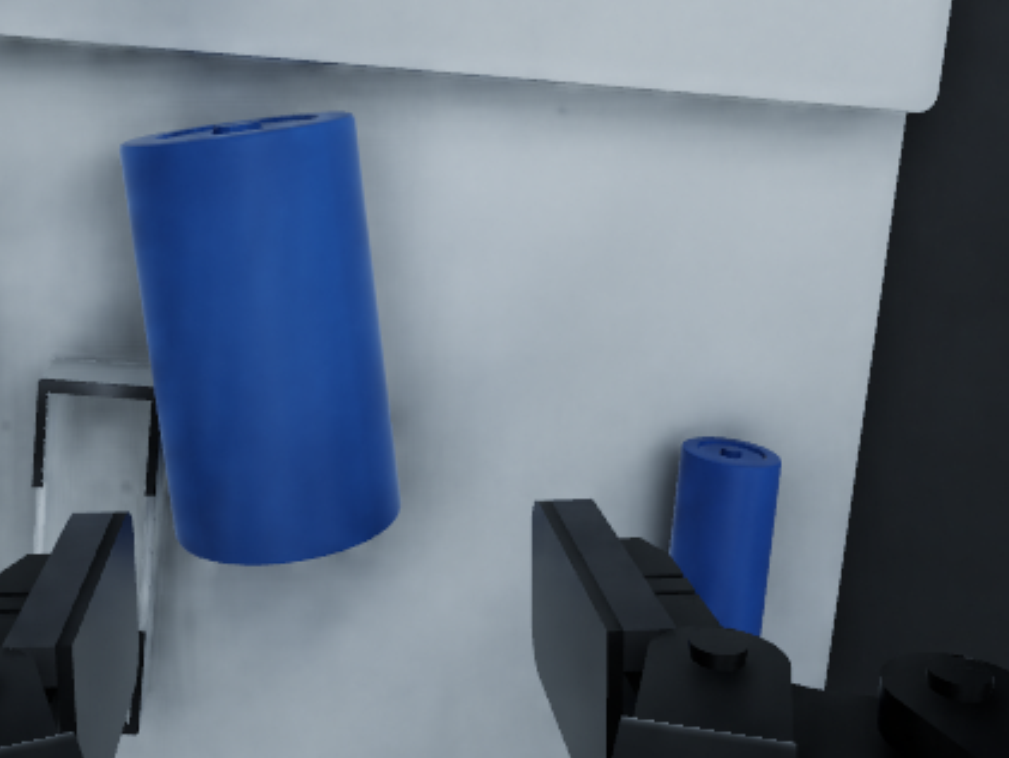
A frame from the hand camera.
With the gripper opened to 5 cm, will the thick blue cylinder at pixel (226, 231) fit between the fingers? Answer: yes
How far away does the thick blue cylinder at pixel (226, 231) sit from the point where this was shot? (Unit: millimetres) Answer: The camera is 165 mm from the thick blue cylinder at pixel (226, 231).
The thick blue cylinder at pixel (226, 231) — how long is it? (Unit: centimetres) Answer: It measures roughly 5.9 cm.
